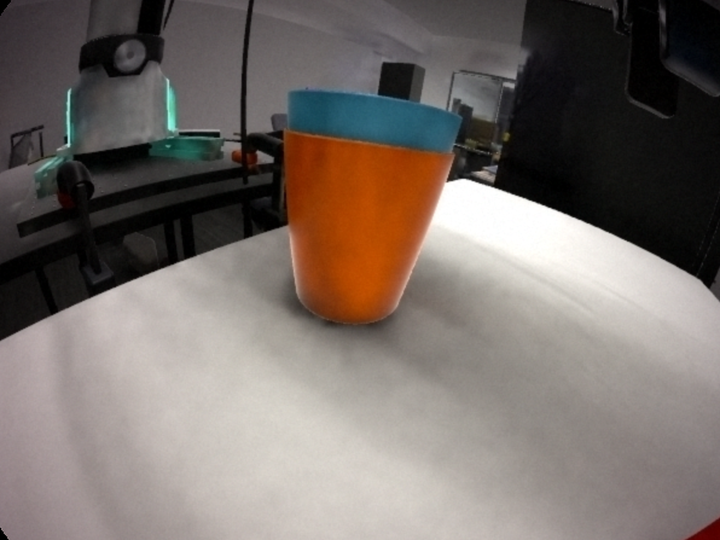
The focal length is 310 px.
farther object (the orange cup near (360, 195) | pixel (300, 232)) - pixel (300, 232)
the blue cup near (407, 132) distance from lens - 9.7 centimeters
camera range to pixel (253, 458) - 8.1 centimeters
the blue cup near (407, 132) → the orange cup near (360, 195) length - 2.8 centimeters
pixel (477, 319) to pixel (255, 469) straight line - 13.7 centimeters
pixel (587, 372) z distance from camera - 13.1 centimeters
